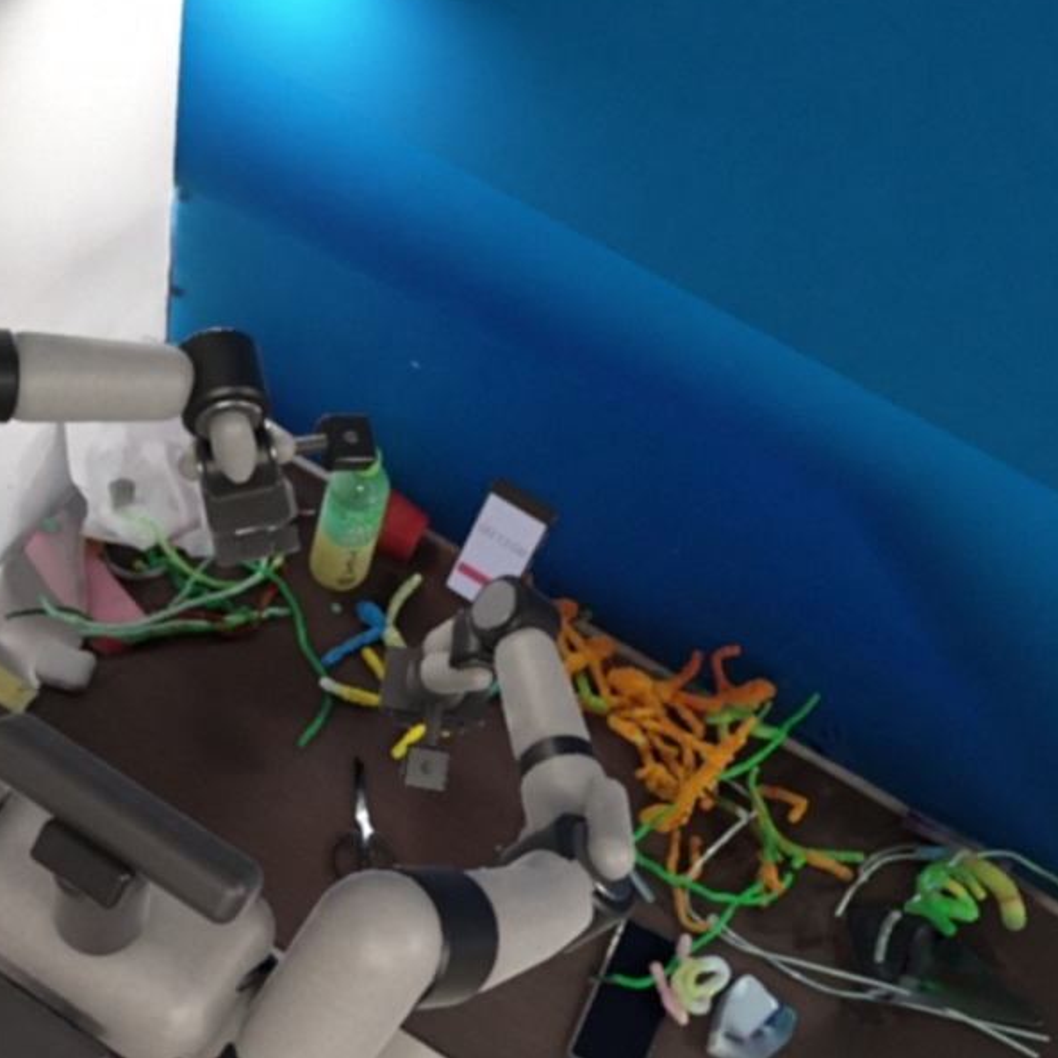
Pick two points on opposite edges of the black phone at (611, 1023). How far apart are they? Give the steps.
True span ≈ 7.5 cm
Opposite edges: (581, 1011), (656, 1041)
Span in pixels = √((656 − 581)² + (1041 − 1011)²) = 81 px
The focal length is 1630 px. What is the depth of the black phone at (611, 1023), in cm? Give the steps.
Depth = focal length × true span / span in pixels = 1630 × 7.5 / 81 = 150.9 cm
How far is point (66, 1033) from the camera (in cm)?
102.2
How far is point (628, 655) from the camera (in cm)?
177.2
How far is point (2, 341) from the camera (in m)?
1.07
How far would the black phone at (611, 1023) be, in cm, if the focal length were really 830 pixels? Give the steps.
Depth = focal length × true span / span in pixels = 830 × 7.5 / 81 = 76.9 cm
